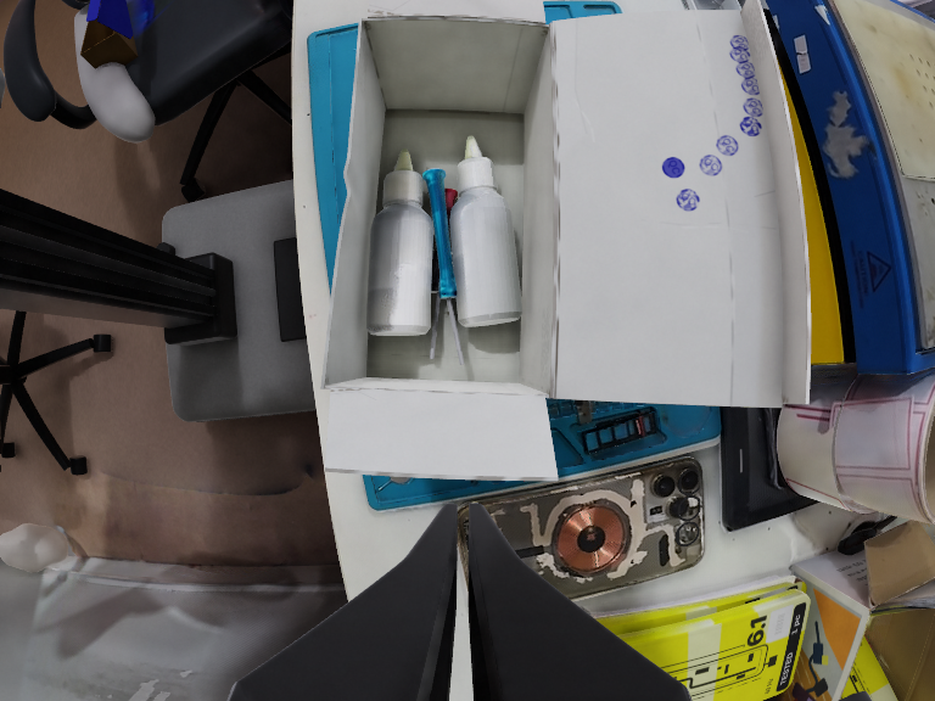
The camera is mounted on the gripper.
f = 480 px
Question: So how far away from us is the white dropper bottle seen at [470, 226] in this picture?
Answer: 248 mm

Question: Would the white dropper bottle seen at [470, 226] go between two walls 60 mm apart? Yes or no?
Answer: Yes

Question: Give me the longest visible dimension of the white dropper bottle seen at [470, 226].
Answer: 73 mm

